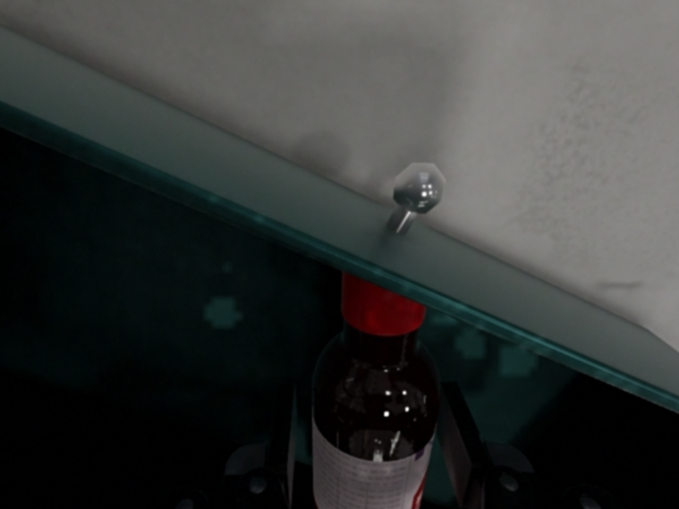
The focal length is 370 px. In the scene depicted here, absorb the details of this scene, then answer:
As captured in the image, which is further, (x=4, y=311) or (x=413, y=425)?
(x=4, y=311)

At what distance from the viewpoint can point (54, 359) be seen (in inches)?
5.61

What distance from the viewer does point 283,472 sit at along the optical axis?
10.3cm

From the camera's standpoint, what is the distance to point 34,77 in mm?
75

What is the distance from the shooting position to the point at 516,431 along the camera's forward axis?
0.17m

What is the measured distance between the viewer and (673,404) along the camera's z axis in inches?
3.33

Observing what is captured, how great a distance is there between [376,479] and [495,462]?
0.04 meters

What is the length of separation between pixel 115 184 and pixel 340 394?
96mm

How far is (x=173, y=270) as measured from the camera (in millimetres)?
129

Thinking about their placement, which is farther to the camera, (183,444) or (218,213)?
(183,444)

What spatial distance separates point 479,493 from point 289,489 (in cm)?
5.6

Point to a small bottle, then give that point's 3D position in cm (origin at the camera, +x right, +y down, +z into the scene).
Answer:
(370,441), at (0.9, 5.6, 10.5)

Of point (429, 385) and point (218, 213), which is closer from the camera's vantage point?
point (218, 213)

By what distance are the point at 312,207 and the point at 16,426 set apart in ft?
0.47

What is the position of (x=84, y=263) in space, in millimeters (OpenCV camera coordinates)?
(-90, 3, 127)

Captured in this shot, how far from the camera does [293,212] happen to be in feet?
0.24

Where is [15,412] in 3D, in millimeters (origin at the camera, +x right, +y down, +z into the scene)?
(-125, 61, 133)

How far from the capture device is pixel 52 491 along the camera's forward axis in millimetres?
116
